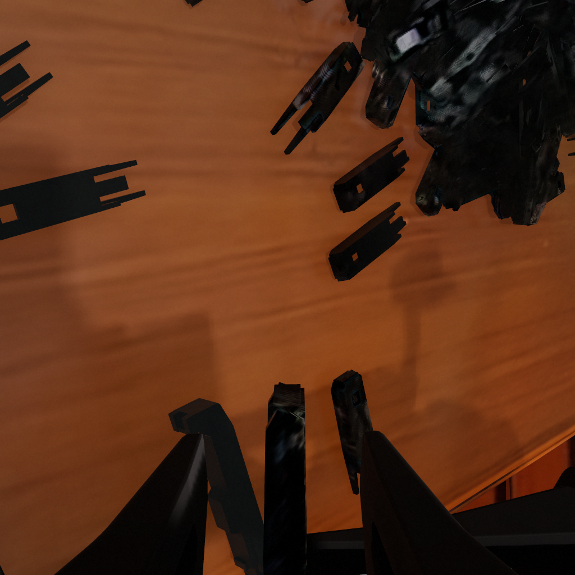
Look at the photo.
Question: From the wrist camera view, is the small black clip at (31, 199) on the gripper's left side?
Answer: Yes.

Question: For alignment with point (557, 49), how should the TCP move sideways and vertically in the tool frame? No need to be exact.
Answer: Right 14 cm / up 2 cm.

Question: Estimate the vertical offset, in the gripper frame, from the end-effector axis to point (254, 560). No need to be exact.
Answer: Down 12 cm.

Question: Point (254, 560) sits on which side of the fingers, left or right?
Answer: Left.

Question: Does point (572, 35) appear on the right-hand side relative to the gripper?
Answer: Yes.

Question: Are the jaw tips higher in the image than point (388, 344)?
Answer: No.

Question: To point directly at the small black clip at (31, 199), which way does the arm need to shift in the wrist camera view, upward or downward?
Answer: Up.

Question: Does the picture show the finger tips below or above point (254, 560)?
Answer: Above.

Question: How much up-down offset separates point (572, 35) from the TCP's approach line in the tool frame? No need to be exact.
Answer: Up 3 cm.

